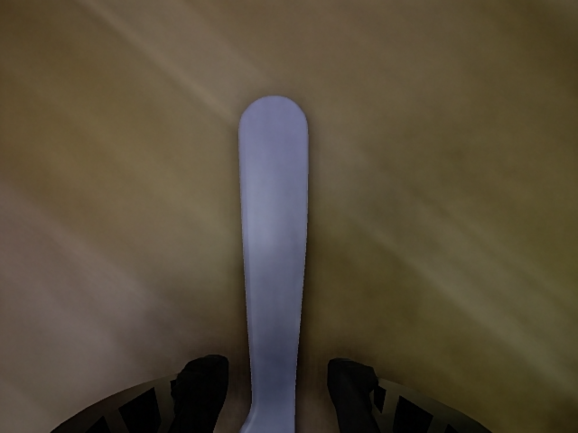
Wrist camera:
depth to the light purple plastic knife at pixel 275,256 (cm): 12.2
depth of the point at 302,355 (cm): 12.4
lens-to-point at 365,84 distance (cm): 12.9
distance camera to the point at 387,399 (cm): 8.4
camera-to-point at 459,299 distance (cm): 12.7
3D distance between the light purple plastic knife at pixel 275,256 and the point at 459,299 (cm): 5.5
depth to the point at 280,296 (cm): 12.1
depth reading for the point at 564,303 (cm): 12.8
